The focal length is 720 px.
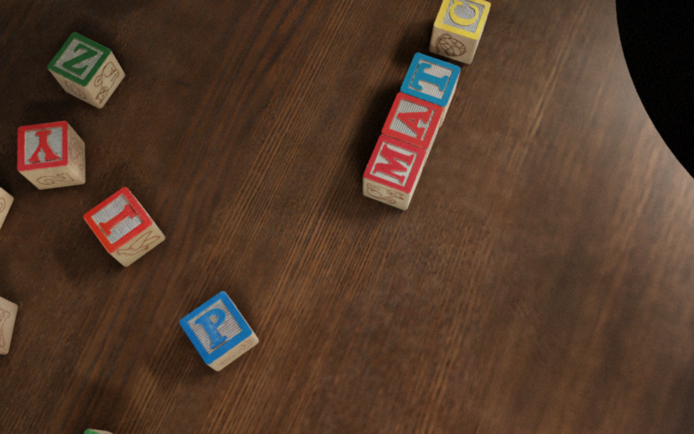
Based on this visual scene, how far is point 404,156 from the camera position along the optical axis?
1.400 feet

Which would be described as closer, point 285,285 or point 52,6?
point 285,285

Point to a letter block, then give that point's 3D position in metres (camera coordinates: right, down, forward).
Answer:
[459,28], at (0.070, -0.118, 0.455)

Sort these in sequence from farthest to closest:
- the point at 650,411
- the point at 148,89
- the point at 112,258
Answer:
the point at 148,89, the point at 112,258, the point at 650,411

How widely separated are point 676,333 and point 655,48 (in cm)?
35.3

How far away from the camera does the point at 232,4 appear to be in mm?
497

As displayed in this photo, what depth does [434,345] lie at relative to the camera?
42.1cm

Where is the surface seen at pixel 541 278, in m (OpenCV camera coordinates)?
(0.117, 0.037, 0.433)

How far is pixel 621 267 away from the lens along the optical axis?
0.43 metres

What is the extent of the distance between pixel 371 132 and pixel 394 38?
71 millimetres

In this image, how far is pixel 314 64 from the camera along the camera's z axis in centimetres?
48.2

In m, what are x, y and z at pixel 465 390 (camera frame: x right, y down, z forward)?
(0.068, 0.099, 0.412)

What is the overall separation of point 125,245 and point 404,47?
0.22 metres

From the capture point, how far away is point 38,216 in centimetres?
44.9

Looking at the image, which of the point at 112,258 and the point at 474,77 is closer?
the point at 112,258

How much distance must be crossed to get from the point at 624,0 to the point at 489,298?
1.078 feet

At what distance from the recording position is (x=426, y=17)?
49.3cm

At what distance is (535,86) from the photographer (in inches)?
18.70
